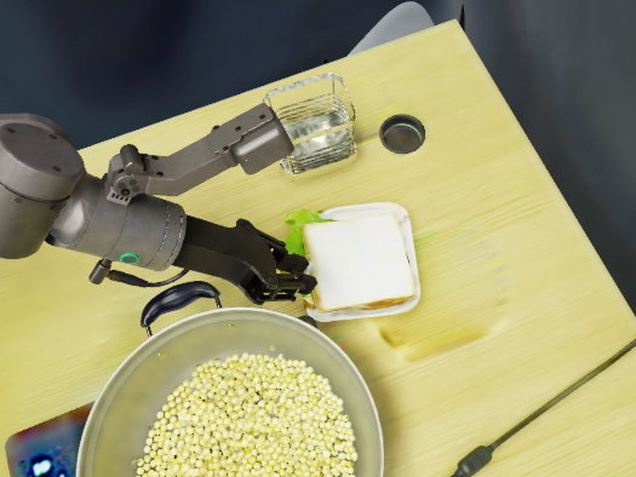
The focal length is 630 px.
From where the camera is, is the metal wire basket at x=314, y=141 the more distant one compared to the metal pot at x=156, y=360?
Yes
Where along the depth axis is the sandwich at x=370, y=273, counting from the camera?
From the lens, the sandwich at x=370, y=273 is about 0.724 meters away.
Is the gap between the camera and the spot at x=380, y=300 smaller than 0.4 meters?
No
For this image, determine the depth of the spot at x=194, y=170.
The z-distance from the camera to the spot at x=194, y=170 is 0.458 meters.
